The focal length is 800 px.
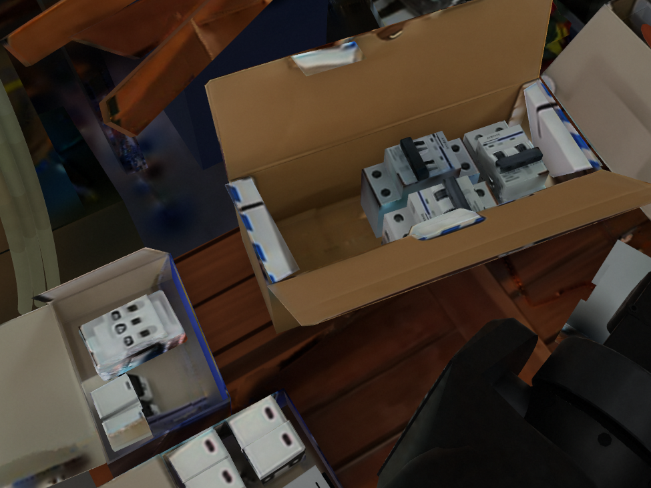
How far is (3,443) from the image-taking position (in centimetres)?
57.7

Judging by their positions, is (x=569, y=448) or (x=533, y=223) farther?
(x=533, y=223)

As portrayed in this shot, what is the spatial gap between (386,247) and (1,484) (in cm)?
31.7

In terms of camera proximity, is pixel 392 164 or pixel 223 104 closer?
pixel 223 104

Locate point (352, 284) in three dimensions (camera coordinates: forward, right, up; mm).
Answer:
(538, 18, -27)

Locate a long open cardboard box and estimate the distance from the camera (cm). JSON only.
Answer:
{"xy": [469, 61], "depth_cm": 61.8}

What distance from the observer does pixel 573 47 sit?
73.1cm

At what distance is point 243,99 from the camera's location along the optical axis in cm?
56.6

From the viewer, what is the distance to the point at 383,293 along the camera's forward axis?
0.508 m

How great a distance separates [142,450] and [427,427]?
0.407m

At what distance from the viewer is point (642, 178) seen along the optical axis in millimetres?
677

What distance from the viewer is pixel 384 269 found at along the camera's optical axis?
1.795 feet

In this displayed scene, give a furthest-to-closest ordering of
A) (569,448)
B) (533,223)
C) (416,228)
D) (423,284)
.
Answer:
1. (416,228)
2. (533,223)
3. (423,284)
4. (569,448)

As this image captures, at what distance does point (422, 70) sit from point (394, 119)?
4.7 cm

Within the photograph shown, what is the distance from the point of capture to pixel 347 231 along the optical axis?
70.6cm

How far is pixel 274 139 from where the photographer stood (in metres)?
0.604

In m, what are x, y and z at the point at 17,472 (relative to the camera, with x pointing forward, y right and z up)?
(0.567, -0.215, -0.160)

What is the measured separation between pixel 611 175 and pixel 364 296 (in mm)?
226
